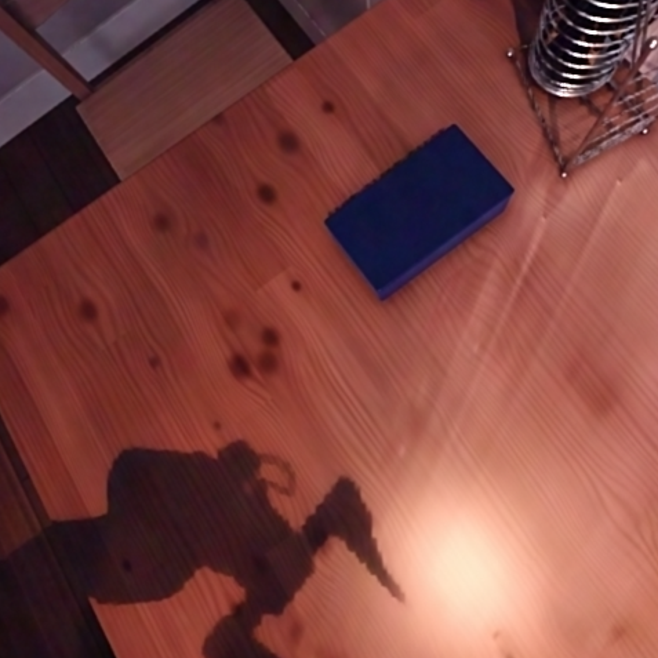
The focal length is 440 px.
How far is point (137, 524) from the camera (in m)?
0.427
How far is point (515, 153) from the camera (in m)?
0.434
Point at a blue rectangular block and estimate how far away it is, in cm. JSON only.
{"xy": [413, 220], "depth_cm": 39.1}
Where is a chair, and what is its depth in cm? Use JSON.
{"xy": [240, 42], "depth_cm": 85.3}
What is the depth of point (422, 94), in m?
0.457
